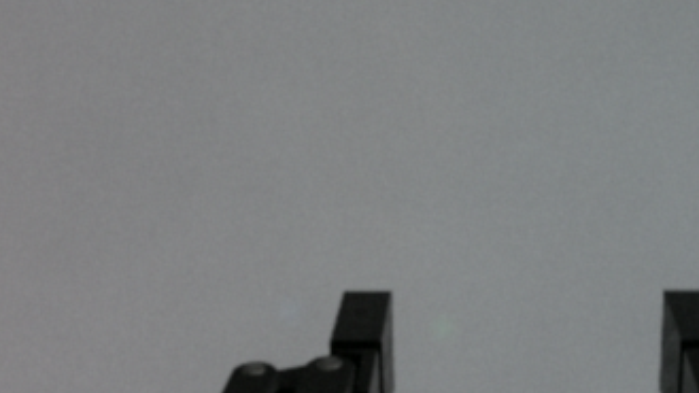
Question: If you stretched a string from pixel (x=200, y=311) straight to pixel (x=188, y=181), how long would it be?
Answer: approx. 4.6 centimetres

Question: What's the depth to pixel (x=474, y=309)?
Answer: approx. 46.6 centimetres

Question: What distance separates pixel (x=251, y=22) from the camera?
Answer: approx. 46.3 centimetres

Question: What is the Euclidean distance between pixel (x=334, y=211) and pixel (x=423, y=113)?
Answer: approx. 4.9 centimetres

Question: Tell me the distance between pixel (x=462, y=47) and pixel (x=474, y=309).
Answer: approx. 9.7 centimetres

